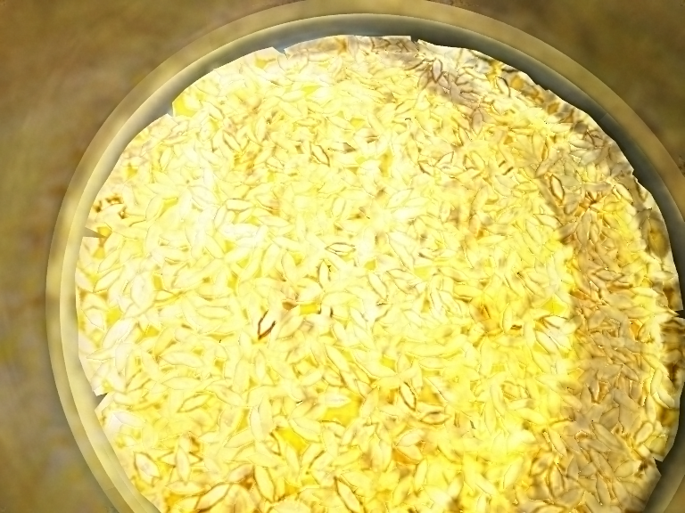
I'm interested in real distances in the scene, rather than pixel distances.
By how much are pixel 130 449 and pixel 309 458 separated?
0.123ft

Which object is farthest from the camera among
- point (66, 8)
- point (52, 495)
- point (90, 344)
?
point (90, 344)

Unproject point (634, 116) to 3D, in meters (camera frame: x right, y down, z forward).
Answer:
(0.078, -0.037, 0.167)

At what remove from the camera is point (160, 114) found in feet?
0.529

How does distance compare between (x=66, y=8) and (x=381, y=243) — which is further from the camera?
(x=381, y=243)

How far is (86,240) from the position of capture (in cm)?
14.5

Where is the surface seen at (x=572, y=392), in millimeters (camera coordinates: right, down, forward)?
(54, 32, 148)

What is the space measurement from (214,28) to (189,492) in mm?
111

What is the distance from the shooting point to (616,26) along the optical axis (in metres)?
0.155

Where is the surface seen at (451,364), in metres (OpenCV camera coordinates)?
(0.025, 0.025, 0.144)

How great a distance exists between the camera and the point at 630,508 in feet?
0.451

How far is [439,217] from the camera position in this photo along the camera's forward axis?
16.0 centimetres

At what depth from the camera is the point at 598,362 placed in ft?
0.488

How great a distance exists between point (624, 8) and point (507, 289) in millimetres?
73

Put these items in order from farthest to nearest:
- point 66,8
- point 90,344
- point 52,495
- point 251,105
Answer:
point 251,105 → point 90,344 → point 66,8 → point 52,495

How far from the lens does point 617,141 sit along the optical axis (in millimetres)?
172

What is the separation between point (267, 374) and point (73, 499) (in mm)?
50

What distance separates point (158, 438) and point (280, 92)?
9.3 cm

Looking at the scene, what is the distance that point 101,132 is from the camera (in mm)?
147

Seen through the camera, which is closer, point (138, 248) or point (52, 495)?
point (52, 495)

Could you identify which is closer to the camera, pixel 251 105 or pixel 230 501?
pixel 230 501

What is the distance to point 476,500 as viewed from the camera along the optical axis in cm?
13.6

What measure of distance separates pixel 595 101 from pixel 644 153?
20 millimetres
